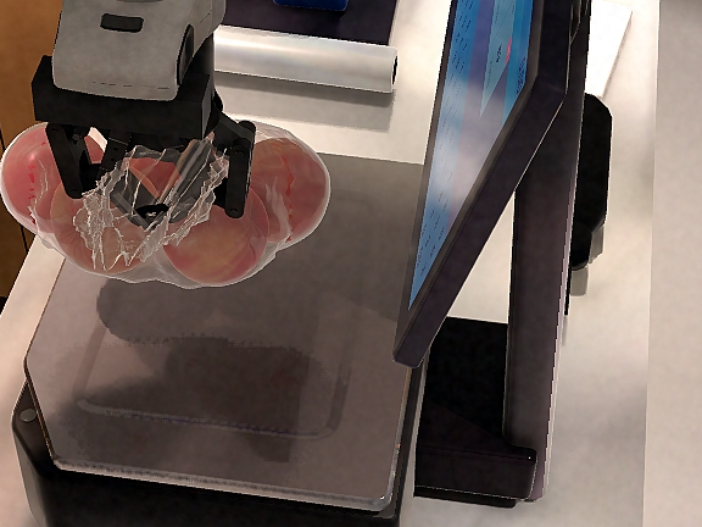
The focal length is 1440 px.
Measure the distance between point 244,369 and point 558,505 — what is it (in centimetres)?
29.7

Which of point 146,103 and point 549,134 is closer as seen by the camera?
point 146,103

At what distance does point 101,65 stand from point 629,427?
685 millimetres

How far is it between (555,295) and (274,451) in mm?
233

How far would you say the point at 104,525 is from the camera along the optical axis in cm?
109.1

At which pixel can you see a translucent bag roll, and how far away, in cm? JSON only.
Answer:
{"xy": [274, 82], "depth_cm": 156.6}

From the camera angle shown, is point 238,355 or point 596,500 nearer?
point 238,355

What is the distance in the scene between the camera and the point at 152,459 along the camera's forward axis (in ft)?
3.42

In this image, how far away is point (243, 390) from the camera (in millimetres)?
1090

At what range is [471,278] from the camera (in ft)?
4.50

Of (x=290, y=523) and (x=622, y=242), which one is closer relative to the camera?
(x=290, y=523)

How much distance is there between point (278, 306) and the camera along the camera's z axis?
1148mm

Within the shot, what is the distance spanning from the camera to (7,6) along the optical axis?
1899 mm

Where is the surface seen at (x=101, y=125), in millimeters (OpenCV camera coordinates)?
(-133, -74, 767)

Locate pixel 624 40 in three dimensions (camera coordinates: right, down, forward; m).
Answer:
(0.310, -0.252, 1.625)

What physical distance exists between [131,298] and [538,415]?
1.102 ft

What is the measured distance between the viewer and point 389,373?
109.8 cm

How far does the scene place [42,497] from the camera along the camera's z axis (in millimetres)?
1086
